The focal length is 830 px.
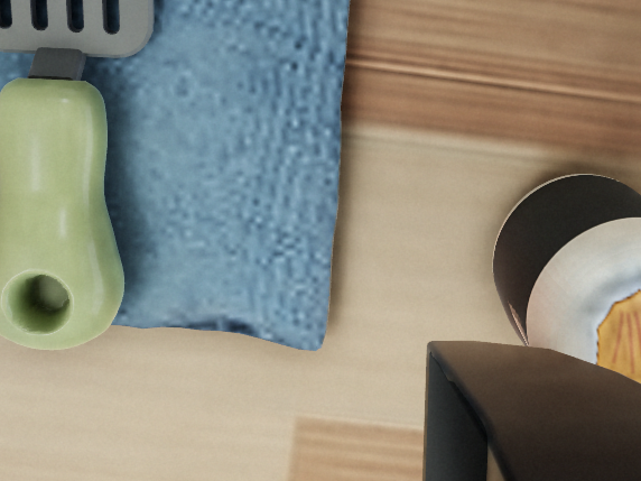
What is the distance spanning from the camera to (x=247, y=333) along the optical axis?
156mm

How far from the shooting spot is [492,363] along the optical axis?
0.069 meters

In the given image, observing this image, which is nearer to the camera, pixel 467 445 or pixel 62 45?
pixel 467 445

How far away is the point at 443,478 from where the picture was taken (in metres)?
0.068

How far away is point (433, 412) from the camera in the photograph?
0.075 m

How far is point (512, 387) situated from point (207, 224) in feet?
0.322

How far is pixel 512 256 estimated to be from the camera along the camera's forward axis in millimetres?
145

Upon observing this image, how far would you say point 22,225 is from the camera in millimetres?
134

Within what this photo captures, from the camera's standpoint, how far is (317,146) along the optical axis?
5.80 inches

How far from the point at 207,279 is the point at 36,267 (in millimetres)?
32

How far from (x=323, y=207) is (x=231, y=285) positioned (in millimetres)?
22

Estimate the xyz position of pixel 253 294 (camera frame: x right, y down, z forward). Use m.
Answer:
(-0.012, 0.010, 0.154)

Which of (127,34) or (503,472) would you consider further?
(127,34)

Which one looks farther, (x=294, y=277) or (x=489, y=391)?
(x=294, y=277)

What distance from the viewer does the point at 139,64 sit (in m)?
0.145

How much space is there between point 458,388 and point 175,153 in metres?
0.098

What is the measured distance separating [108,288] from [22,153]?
0.026m

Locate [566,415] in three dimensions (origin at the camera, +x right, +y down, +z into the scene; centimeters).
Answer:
(1.6, 1.1, 5.5)

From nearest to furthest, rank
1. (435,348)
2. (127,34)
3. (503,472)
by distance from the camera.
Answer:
(503,472) → (435,348) → (127,34)

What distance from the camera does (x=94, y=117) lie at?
0.136 m

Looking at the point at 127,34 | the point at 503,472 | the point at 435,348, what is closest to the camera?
the point at 503,472

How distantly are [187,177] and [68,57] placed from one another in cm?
2.9

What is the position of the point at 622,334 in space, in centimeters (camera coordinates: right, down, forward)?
(4.5, 1.4, 12.4)
